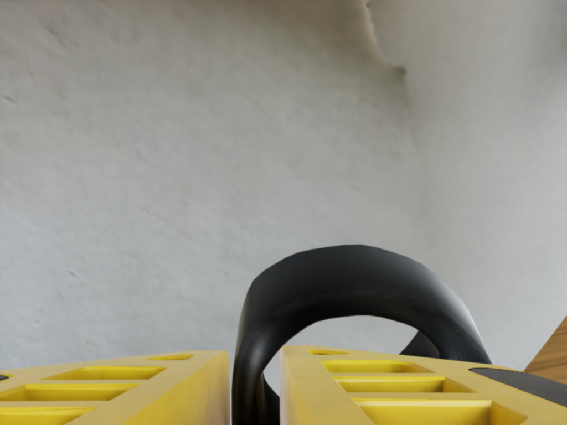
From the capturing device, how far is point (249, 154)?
0.138m

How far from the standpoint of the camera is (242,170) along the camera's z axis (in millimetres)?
141

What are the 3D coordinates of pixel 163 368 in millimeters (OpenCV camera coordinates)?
(-15, 19, 64)

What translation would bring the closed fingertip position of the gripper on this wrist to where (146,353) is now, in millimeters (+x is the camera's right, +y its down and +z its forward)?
(-42, 18, 91)

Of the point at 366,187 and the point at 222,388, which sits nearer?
the point at 222,388

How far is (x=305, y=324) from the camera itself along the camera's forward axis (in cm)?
7.1

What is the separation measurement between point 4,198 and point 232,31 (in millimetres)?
77

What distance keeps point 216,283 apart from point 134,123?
56mm

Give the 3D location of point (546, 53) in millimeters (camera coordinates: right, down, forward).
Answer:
(64, -39, 128)

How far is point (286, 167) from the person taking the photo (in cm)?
14.1

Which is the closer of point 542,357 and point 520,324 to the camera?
point 520,324

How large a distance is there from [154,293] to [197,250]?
0.022 meters

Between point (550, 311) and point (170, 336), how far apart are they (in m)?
0.128

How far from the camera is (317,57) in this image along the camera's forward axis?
0.125 m

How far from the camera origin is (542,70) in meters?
0.130

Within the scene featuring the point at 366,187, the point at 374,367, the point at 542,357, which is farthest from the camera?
the point at 542,357

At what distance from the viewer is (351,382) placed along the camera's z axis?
52 millimetres

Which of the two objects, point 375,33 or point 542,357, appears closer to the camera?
point 375,33

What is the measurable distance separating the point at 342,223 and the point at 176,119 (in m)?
0.055

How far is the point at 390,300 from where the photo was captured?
6.9 centimetres

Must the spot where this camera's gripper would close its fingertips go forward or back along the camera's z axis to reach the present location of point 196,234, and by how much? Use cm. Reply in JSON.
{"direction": "forward", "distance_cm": 6.5}

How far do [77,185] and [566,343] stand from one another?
4.708ft

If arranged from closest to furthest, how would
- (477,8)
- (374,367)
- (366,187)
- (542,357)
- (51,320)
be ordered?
(374,367), (477,8), (366,187), (51,320), (542,357)

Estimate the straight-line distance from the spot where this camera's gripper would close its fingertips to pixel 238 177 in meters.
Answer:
0.068

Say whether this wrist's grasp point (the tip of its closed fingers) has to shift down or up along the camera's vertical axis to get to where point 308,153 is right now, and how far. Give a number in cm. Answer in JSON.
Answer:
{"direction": "up", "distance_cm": 4.5}

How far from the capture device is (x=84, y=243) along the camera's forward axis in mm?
151

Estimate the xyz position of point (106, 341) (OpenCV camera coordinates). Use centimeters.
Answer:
(-5.8, 4.3, 17.4)
